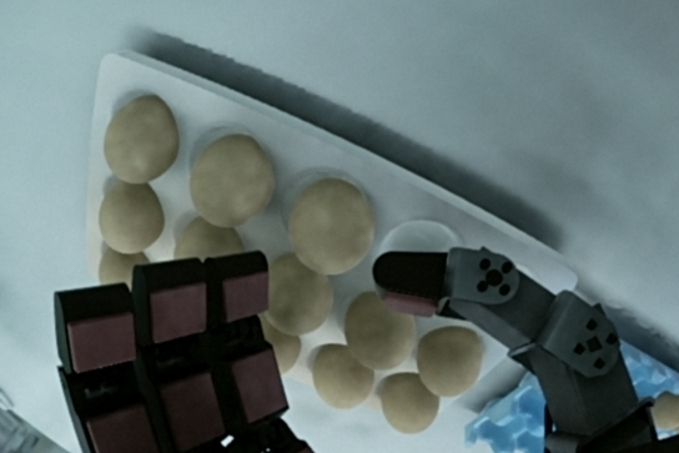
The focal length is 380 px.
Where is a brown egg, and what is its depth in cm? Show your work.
Pixel: (343, 219)
Opposite edges: (309, 184), (351, 268)
Span in the image = √((351 - 309)² + (268 - 184)²) = 94 px
True span ≈ 4.4 cm
Depth = focal length · true span / span in the image = 380 · 4.4 / 94 = 17.8 cm
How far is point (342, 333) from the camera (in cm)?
22.6
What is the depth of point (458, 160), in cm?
18.8
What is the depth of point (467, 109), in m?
0.17
